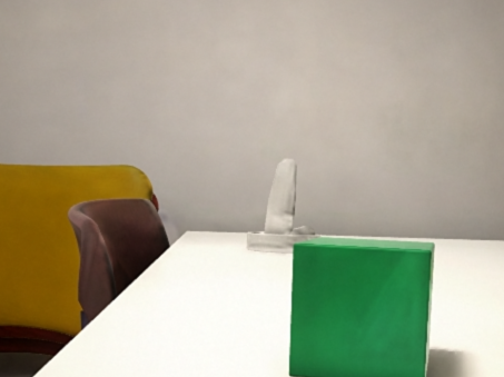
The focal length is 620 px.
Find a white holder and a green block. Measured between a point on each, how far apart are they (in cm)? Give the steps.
White holder: pixel (285, 186), depth ≈ 79.7 cm
Green block: pixel (385, 291), depth ≈ 21.9 cm
Offset in the image plane ≈ 12.3 cm
Depth offset = 79.7 − 21.9 = 57.8 cm
Distance = √(offset in the image plane² + depth offset²) = √(12.3² + 57.8²) = 59.1 cm
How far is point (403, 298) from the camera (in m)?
0.22
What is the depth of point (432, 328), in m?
0.33
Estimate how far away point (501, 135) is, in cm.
136.0
